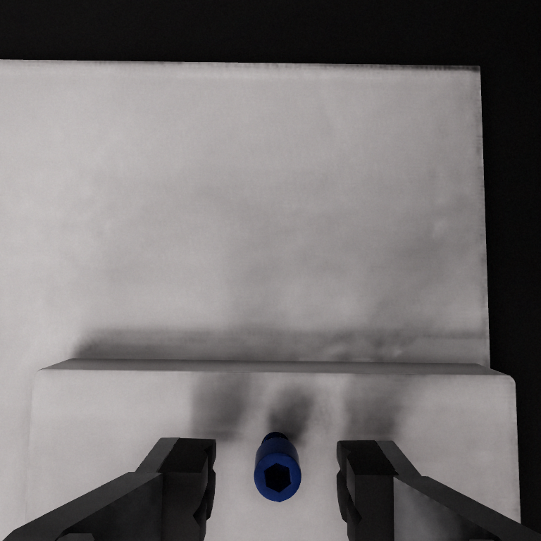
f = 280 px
From the camera, how far is the small blue cylinder at pixel (280, 475)? In m, please. 0.078
Give me the direct distance from the small blue cylinder at pixel (280, 475) to pixel (526, 26). In m, please. 0.192
What's the z-distance of pixel (256, 33) from the camera? In m, please. 0.117
How far would I have to move to get from pixel (84, 391) to pixel (301, 301) in a straight line? In m, please. 0.075
I'd like the distance from the camera to pixel (113, 429). In m, please. 0.088
Can you tell me whether pixel (526, 26) or pixel (84, 391) is closer to the camera? pixel (84, 391)
How far does pixel (95, 241) sit from pixel (256, 33)? In m, please. 0.106
